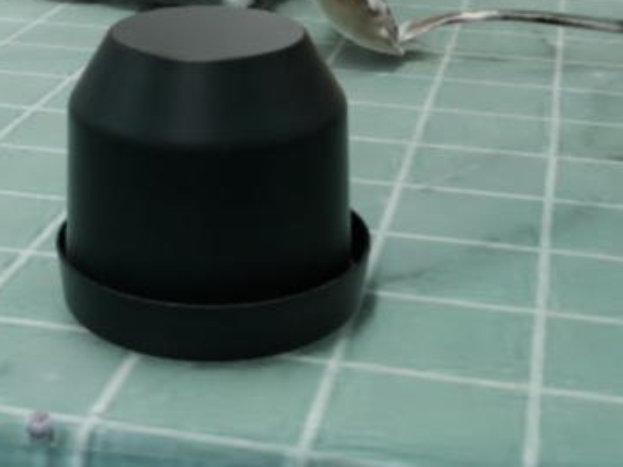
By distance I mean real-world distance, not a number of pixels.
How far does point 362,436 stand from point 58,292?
0.332 ft

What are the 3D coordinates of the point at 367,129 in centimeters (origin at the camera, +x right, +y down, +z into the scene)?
(2.0, -3.8, 44.9)

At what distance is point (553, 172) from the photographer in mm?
414

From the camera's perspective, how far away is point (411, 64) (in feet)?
1.72

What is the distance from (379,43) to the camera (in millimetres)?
509

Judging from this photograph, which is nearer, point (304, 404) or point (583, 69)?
point (304, 404)

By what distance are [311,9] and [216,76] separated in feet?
1.08

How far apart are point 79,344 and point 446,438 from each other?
94mm

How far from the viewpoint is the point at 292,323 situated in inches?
11.63

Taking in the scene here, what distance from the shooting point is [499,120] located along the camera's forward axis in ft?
1.51

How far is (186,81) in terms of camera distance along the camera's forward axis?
0.28m

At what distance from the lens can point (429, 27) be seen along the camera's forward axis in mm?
521

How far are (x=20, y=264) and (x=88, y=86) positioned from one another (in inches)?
2.77

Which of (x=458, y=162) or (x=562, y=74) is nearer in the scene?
(x=458, y=162)

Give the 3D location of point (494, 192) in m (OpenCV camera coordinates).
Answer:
(0.059, -0.013, 0.398)

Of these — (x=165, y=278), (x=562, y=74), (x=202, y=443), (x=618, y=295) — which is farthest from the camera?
(x=562, y=74)

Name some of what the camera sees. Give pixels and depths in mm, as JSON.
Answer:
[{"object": "black round tray", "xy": [274, 325], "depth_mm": 293}, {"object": "silver ladle", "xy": [351, 4], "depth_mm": 495}]

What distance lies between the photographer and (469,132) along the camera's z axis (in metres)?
0.45
